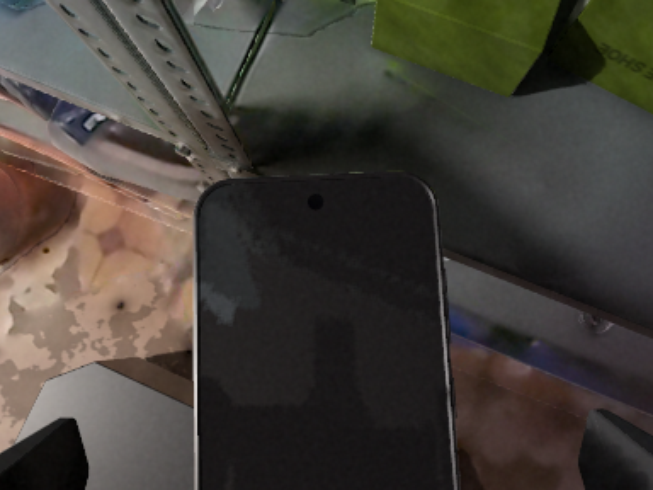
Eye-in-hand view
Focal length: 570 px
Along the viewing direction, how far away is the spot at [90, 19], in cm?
The spot at [90, 19] sits 27.5 centimeters from the camera.
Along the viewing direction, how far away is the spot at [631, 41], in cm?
The spot at [631, 41] sits 38.8 centimeters from the camera.
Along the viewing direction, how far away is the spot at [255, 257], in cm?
The spot at [255, 257] sits 16.6 centimeters from the camera.
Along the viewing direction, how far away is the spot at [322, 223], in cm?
The spot at [322, 223] sits 16.7 centimeters from the camera.
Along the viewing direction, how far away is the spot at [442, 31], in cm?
The spot at [442, 31] sits 39.8 centimeters from the camera.
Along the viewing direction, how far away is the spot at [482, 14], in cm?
The spot at [482, 14] sits 38.1 centimeters from the camera.
